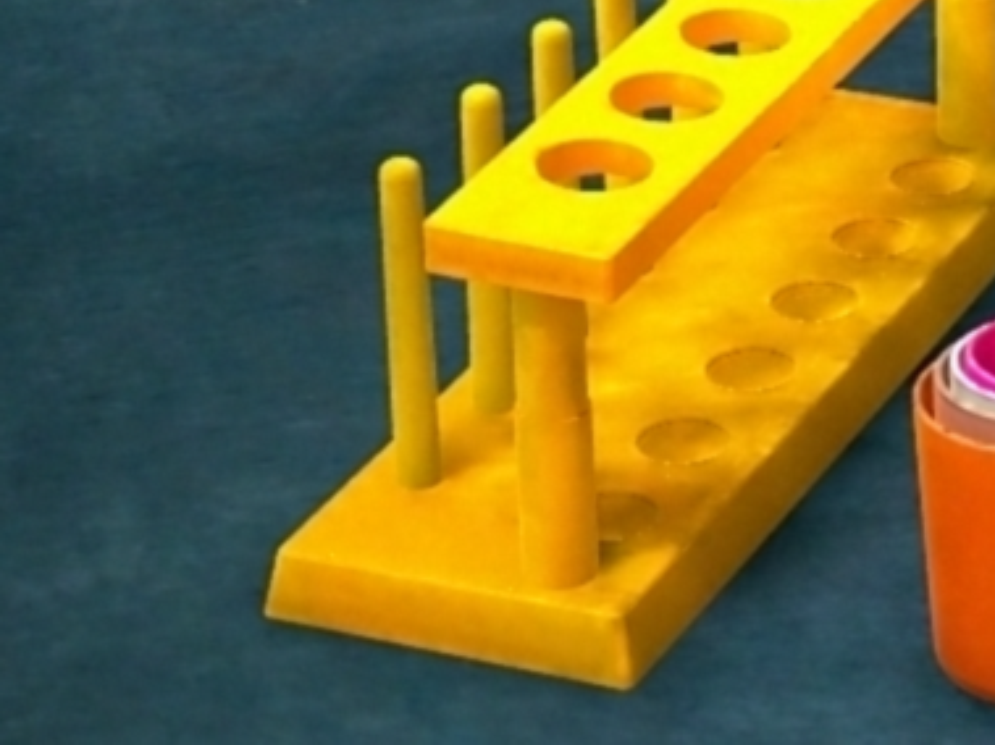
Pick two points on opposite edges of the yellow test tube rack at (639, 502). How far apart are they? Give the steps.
Real span ≈ 9.4 cm
Edge pixels: (535, 98), (881, 406)
Span in pixels = √((881 - 535)² + (406 - 98)²) = 463 px
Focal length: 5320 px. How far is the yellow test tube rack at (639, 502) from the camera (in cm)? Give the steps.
Depth = focal length · real span / span in pixels = 5320 · 9.4 / 463 = 108.0 cm
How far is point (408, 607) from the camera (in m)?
0.987
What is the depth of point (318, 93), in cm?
122.0
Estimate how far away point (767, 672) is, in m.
0.978
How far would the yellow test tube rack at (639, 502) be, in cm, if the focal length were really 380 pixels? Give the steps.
Depth = focal length · real span / span in pixels = 380 · 9.4 / 463 = 7.7 cm
